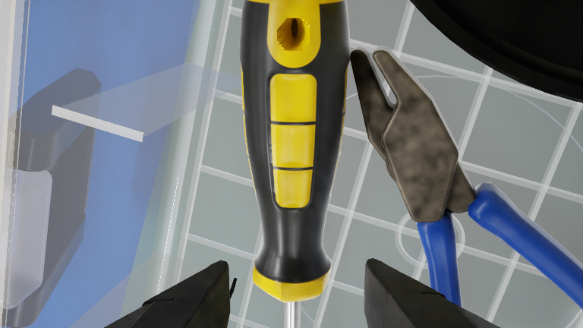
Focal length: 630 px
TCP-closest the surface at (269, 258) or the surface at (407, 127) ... The surface at (269, 258)
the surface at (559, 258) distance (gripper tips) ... 6.8 cm
